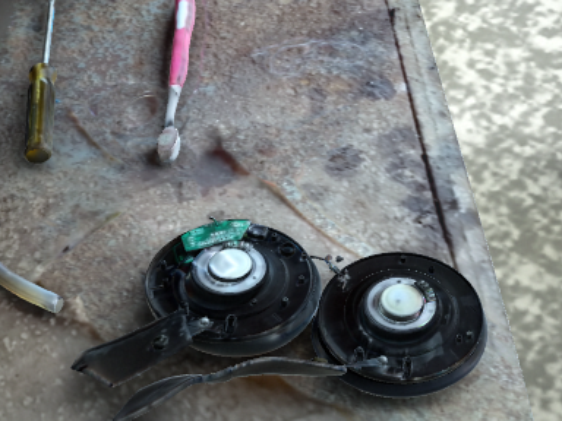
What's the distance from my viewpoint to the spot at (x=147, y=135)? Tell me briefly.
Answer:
1145mm from the camera.
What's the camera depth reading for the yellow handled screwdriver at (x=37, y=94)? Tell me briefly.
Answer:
Approximately 1148mm.
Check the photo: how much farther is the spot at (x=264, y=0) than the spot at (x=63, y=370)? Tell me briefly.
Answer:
Depth difference is 232mm.
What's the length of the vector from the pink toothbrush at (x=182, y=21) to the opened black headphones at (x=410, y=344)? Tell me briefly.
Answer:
It's about 374mm.
